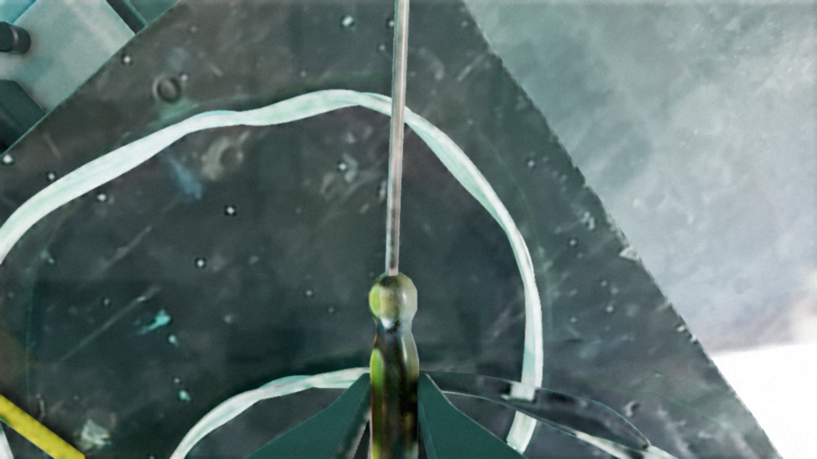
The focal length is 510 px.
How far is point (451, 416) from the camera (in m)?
0.116
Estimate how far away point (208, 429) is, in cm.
21.0
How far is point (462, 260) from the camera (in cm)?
20.3
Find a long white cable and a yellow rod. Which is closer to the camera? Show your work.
Long white cable: at (566, 407), depth ~ 18.2 cm
Yellow rod: at (51, 441), depth ~ 21.0 cm
Compare the depths: 18.2 < 21.0
Closer: long white cable
